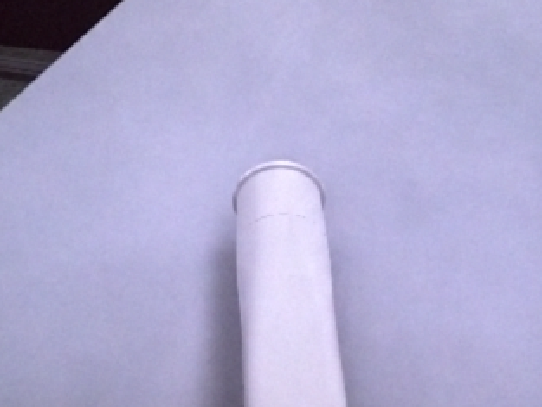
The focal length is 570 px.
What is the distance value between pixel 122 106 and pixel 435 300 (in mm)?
143

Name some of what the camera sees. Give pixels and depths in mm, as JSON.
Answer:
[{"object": "white tapered container", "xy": [271, 251], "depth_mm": 128}]

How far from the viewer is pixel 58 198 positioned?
18.5cm

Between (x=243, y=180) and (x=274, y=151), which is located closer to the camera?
(x=243, y=180)

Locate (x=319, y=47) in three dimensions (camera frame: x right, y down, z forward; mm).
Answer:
(22, -71, 265)

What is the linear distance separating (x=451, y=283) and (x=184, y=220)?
8.0cm

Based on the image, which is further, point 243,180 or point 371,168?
point 371,168

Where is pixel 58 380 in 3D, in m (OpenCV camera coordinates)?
(-0.051, 0.042, 0.134)

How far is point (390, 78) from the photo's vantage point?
9.53 inches

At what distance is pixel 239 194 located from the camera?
154mm

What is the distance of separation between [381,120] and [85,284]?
4.87 inches

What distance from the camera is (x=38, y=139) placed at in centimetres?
21.0

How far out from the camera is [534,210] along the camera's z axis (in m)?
0.18

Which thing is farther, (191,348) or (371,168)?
(371,168)

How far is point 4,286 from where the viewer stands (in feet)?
0.51

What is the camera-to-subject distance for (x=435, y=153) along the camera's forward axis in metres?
0.20

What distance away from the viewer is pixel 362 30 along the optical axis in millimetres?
278

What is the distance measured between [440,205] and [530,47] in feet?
0.41
